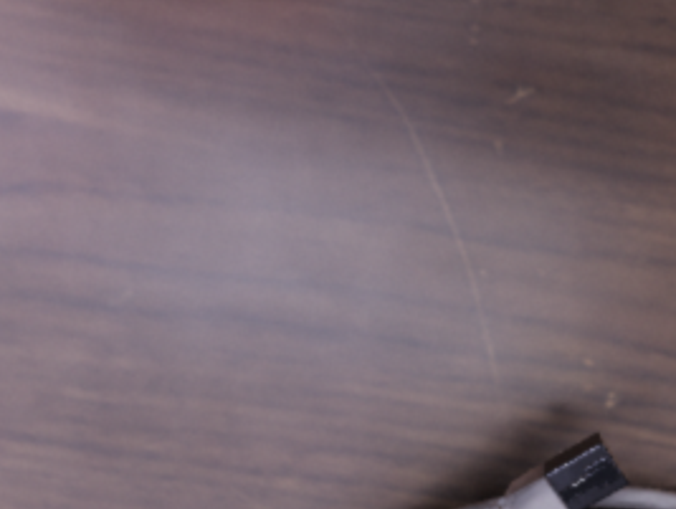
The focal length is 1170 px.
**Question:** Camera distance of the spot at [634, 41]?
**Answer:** It's roughly 10.2 inches from the lens.

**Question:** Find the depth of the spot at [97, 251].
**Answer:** 10.4 inches from the camera.

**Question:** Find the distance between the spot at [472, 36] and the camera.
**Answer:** Depth: 10.1 inches.

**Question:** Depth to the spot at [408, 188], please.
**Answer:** 10.3 inches from the camera.

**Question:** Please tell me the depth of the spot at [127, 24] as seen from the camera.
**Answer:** Its depth is about 10.0 inches.

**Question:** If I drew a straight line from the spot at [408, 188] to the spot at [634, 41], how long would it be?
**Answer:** Estimated: 2.3 inches.

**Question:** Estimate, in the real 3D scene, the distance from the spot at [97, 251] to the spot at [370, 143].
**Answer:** Estimated: 2.6 inches.

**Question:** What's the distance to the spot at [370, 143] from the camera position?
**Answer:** It's 10.3 inches away.

